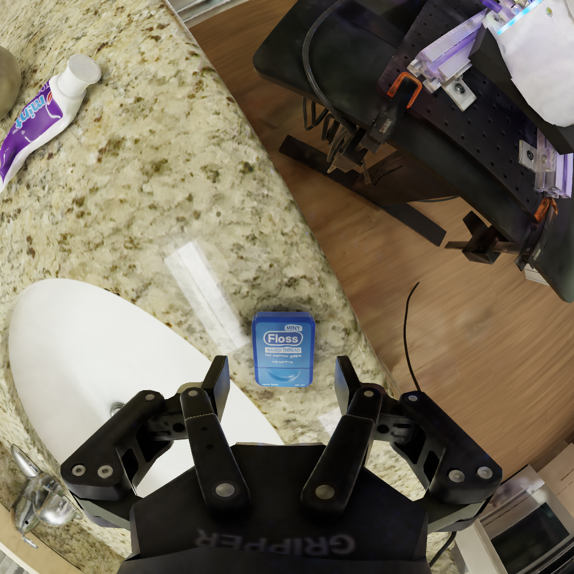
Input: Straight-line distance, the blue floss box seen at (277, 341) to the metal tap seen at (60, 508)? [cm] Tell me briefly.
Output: Around 33.0 cm, point to point.
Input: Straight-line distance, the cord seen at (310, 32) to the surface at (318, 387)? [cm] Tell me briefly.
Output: Around 33.9 cm, point to point.
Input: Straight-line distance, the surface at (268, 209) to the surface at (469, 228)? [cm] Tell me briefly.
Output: Around 42.1 cm, point to point.
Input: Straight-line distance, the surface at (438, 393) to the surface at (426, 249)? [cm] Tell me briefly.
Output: Around 67.9 cm, point to point.
